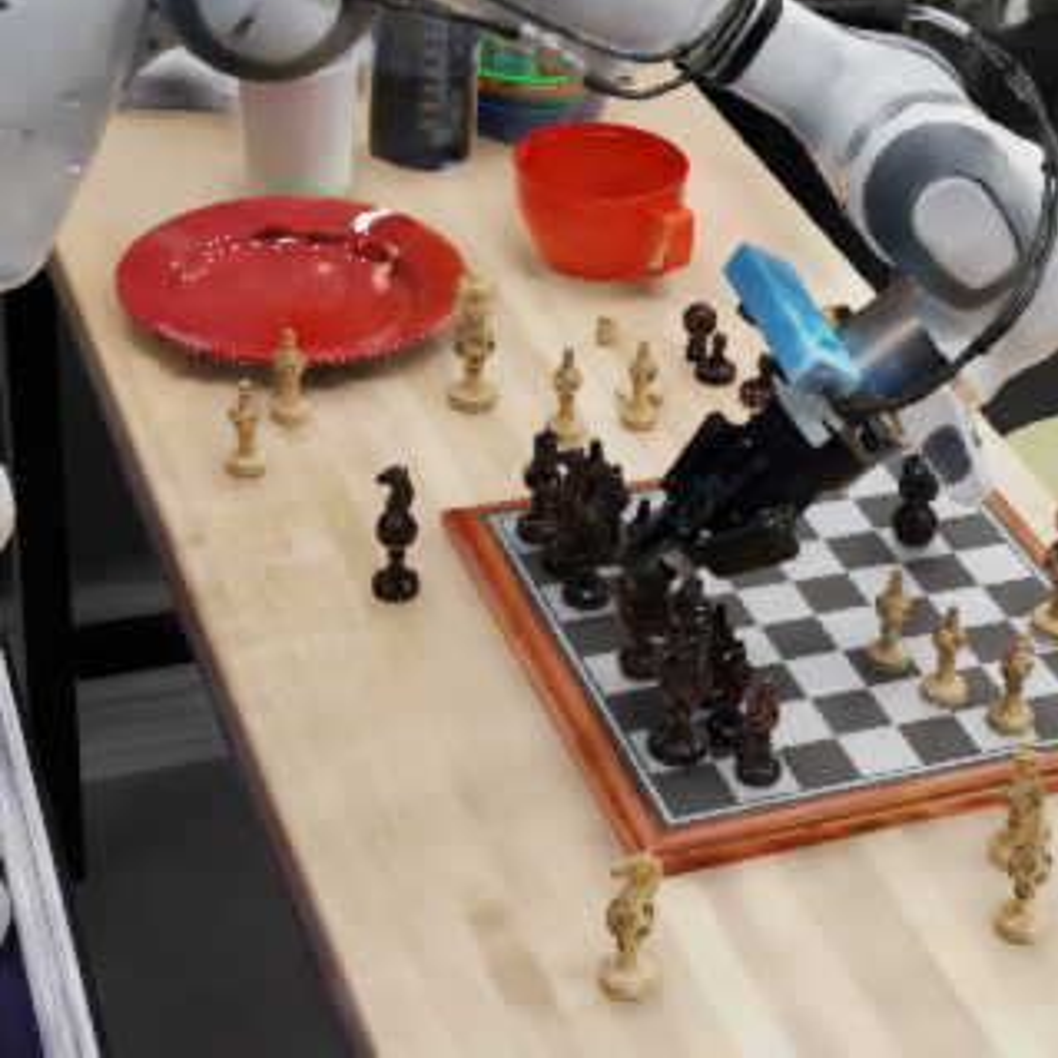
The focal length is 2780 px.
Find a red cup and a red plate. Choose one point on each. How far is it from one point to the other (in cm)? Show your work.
Red cup: pixel (625, 213), depth ≈ 211.6 cm
Red plate: pixel (227, 286), depth ≈ 208.9 cm
Gap across the image ≈ 30.2 cm
Depth gap = 211.6 − 208.9 = 2.7 cm
Distance = √(gap across the image² + depth gap²) = √(30.2² + 2.7²) = 30.3 cm
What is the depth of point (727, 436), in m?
1.64
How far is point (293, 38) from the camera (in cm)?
132.2
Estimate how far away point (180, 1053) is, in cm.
277.2
